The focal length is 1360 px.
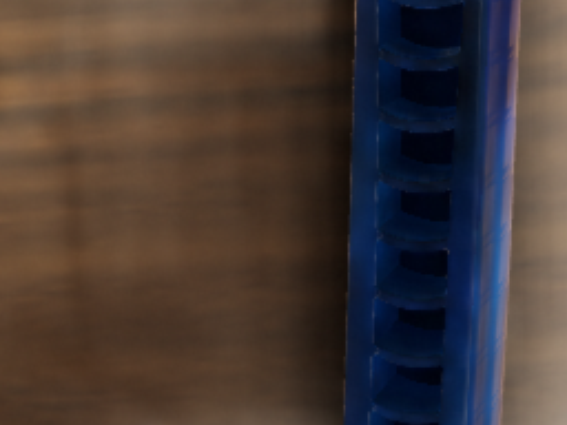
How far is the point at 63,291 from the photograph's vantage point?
4.41 inches

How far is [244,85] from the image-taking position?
10.6cm

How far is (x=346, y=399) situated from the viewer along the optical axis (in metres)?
0.102

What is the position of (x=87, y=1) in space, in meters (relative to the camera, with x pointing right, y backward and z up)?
(-0.015, -0.106, 0.017)

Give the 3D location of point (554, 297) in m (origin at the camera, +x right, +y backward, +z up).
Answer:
(0.022, -0.108, -0.007)

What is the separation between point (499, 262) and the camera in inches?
3.89

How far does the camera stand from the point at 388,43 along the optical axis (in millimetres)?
95

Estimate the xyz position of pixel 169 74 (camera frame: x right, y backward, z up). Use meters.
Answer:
(-0.009, -0.107, 0.011)

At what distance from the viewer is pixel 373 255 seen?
9.8cm

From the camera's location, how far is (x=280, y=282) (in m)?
0.110

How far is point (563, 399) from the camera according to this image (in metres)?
0.110

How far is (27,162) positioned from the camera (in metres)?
0.110
